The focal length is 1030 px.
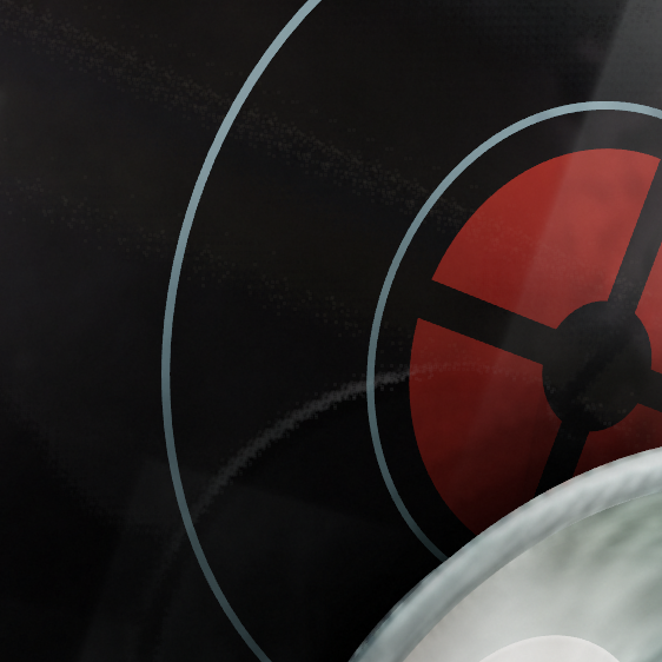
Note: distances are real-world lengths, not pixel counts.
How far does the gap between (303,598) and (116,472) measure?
2.7cm

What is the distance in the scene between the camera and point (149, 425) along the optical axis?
0.355 feet

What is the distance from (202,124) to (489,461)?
5.1 cm

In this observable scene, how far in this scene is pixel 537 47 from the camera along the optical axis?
0.121m

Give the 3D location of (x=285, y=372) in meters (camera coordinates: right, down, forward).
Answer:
(-0.005, 0.005, 0.113)

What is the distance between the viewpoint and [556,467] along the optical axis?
0.127 m

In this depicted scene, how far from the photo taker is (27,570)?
105 millimetres

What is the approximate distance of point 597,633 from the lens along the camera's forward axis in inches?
5.14

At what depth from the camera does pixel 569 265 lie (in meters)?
0.125

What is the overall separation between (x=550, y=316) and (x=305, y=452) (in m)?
0.034

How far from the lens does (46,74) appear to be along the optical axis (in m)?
0.102

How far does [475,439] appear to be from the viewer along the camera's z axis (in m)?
0.122

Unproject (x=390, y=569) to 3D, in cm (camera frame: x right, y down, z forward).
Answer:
(0.7, 2.8, 12.0)

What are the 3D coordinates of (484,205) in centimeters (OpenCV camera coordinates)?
(1.7, -1.4, 12.0)

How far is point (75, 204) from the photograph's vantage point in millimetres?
104
